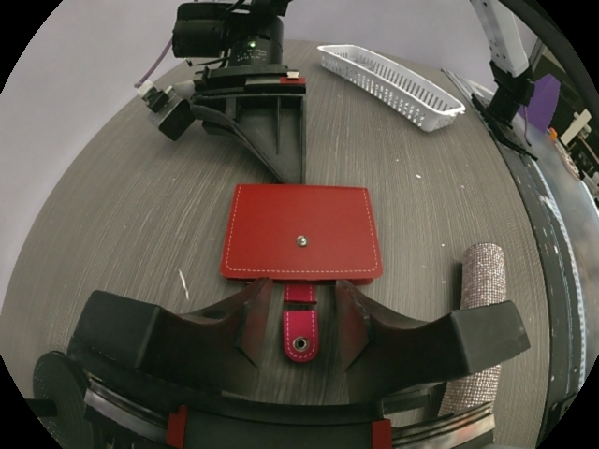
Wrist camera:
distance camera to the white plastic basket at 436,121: 23 cm.
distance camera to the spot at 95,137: 26 cm.
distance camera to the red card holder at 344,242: 15 cm.
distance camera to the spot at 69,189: 20 cm.
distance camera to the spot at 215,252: 16 cm.
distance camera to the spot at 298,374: 12 cm.
